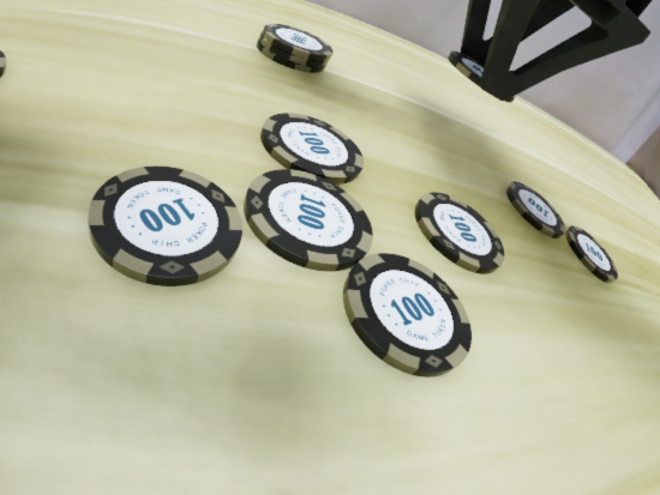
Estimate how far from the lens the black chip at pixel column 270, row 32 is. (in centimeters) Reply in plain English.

The camera is 21 cm from the black chip at pixel column 270, row 32.

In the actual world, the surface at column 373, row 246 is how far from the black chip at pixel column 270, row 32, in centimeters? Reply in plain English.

Just about 14 cm.

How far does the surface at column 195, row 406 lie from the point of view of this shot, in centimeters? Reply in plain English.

Depth: 8 cm.

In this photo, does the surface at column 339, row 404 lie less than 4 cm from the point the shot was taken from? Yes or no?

No.

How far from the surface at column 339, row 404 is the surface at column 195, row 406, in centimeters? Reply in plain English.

It comes to 3 cm.

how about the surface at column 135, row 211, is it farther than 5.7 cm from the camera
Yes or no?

Yes.

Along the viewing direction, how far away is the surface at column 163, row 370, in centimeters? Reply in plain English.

Somewhere near 8 cm.

